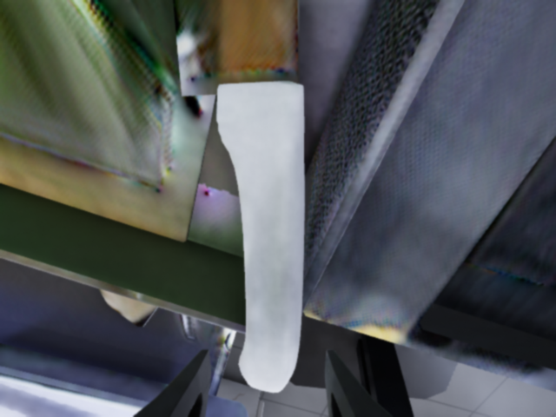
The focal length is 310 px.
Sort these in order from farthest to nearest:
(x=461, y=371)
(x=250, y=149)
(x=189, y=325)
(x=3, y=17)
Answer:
(x=461, y=371), (x=189, y=325), (x=3, y=17), (x=250, y=149)

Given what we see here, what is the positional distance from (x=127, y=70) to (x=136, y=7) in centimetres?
2.6

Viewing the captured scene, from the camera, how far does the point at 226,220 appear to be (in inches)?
6.89

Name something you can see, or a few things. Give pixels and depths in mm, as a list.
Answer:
- knife (270, 175): 113 mm

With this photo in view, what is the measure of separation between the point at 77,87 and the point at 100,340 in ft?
0.643

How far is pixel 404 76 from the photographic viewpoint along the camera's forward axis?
0.330 feet

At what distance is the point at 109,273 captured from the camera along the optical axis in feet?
0.525

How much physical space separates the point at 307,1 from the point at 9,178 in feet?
0.592

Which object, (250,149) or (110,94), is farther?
(110,94)

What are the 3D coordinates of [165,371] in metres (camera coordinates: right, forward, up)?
(-0.093, 0.259, -0.134)

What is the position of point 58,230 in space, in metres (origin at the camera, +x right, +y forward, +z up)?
(-0.117, 0.168, -0.012)

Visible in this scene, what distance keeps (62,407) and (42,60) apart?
304 millimetres

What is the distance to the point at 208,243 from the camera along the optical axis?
0.603 feet

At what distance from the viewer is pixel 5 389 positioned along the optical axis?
28.5 centimetres

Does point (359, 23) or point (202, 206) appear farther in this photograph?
point (202, 206)

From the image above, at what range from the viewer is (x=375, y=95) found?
0.368 ft

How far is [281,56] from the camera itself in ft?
0.349

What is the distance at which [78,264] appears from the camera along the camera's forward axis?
15.9cm
